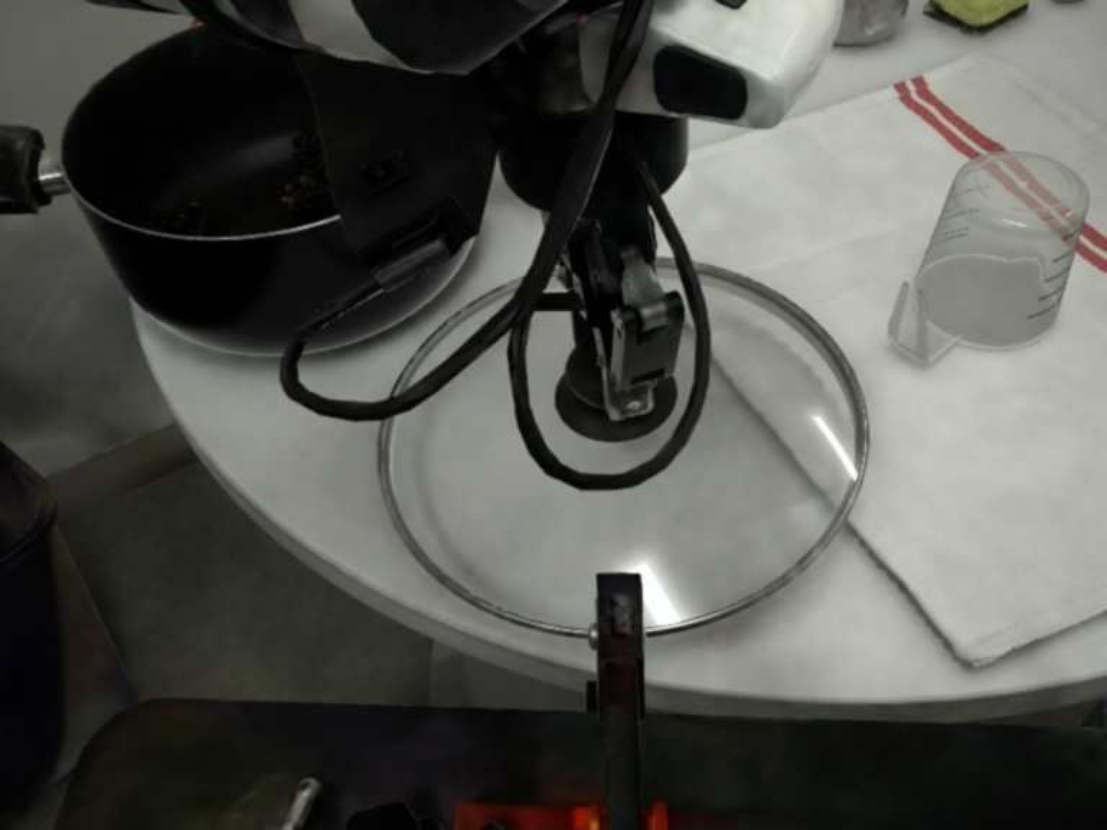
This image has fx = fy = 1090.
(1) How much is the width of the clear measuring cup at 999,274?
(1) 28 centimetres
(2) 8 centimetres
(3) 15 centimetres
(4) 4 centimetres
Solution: 2
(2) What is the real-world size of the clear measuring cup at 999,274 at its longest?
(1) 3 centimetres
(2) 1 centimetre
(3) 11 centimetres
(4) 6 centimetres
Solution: 3
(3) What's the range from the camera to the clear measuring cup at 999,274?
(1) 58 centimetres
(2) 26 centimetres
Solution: 1
